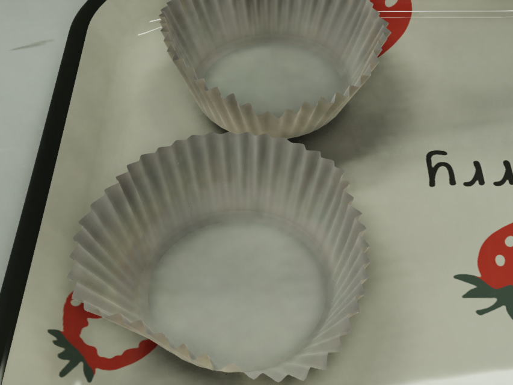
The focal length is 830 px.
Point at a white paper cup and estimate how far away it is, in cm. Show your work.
Position in the image: (243, 296)
Edge pixels: (93, 202), (364, 293)
Span in the image = √((364 - 93)² + (293 - 202)²) = 286 px
Real span ≈ 7.6 cm
Depth = focal length · real span / span in the image = 830 · 7.6 / 286 = 22.1 cm
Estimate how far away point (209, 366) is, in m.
0.212
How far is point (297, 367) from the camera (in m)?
0.207
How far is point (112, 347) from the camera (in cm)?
23.2
